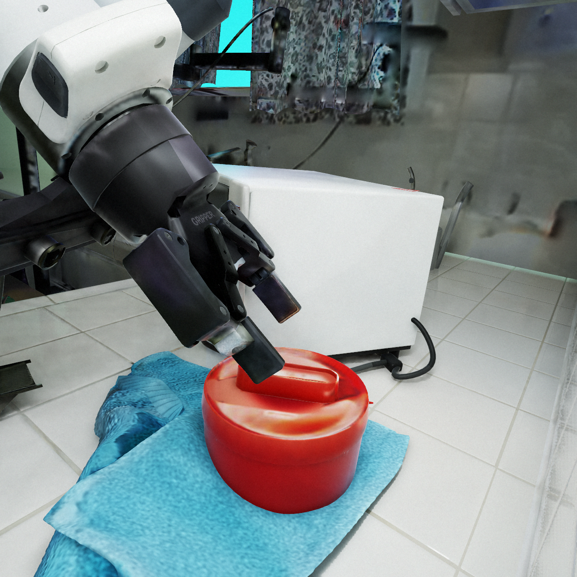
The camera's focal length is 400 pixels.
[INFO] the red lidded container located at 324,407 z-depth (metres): 0.28
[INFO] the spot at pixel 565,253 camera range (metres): 0.96
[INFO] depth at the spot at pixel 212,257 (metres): 0.24
